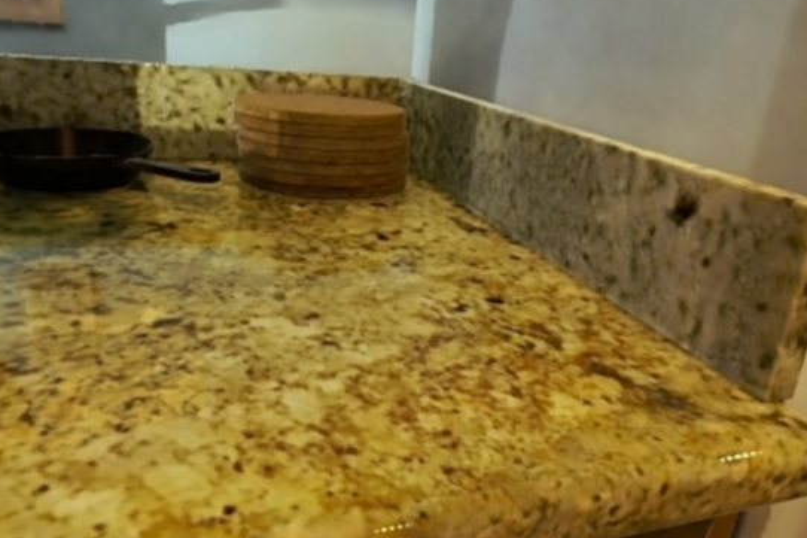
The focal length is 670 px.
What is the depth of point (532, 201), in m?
0.54
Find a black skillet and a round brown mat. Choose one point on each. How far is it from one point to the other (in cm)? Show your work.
Black skillet: pixel (106, 161), depth ≈ 58.8 cm
Round brown mat: pixel (344, 145), depth ≈ 63.4 cm
Difference in the image plane ≈ 20.4 cm
Depth difference = 63.4 - 58.8 = 4.6 cm
Total distance = √(difference in the image plane² + depth difference²) = √(20.4² + 4.6²) = 20.9 cm
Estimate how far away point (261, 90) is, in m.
0.76
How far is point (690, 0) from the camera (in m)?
0.39
